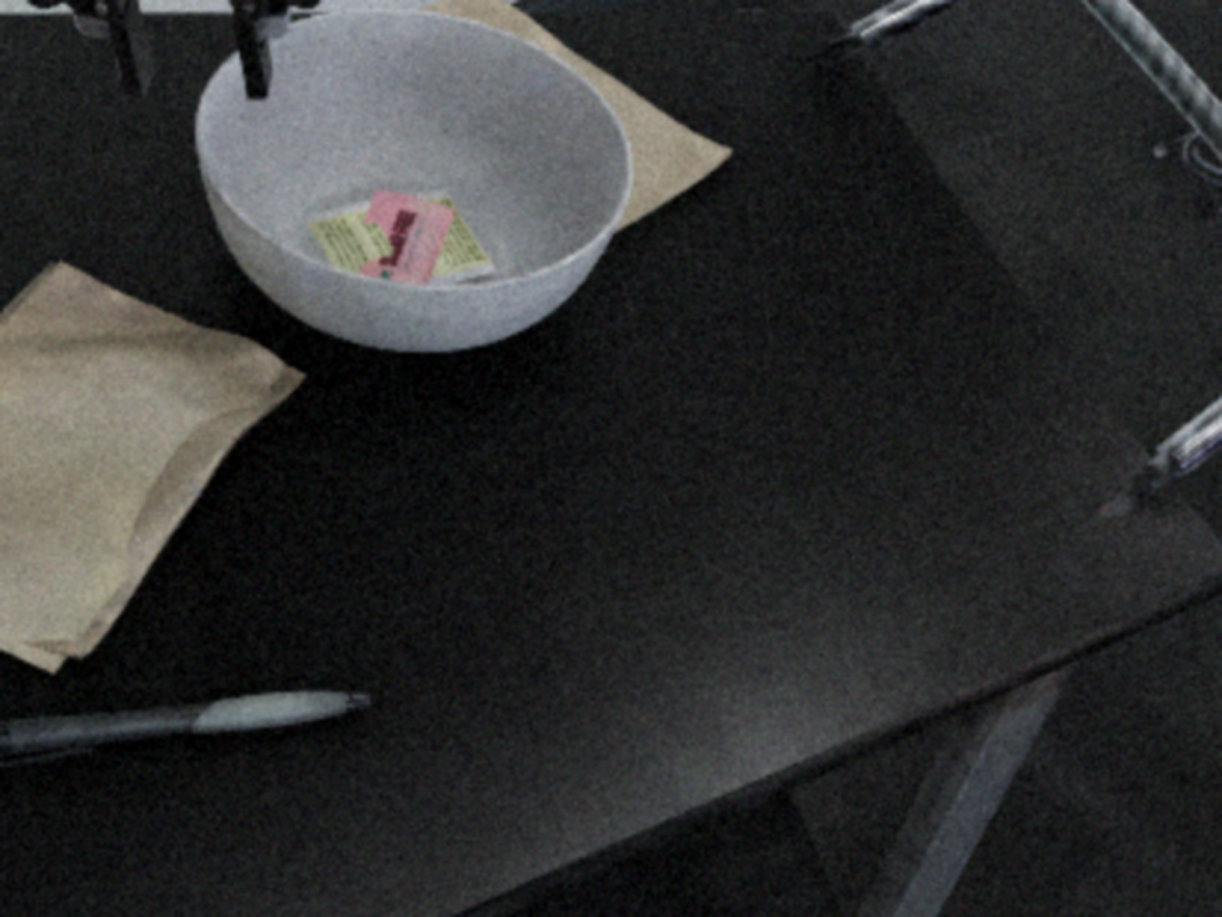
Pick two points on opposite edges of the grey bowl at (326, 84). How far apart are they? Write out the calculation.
Physical span ≈ 16.9 cm
Edge pixels: (204, 180), (633, 180)
Span in pixels = 633 − 204 = 429 px
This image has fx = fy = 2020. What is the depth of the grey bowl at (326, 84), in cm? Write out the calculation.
Distance = focal length × physical span / span in pixels = 2020 × 16.9 / 429 = 79.6 cm
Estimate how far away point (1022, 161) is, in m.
2.638
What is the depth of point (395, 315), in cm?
75.0
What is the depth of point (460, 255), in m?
0.837
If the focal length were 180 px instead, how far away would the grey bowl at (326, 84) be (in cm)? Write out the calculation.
Distance = focal length × physical span / span in pixels = 180 × 16.9 / 429 = 7.1 cm
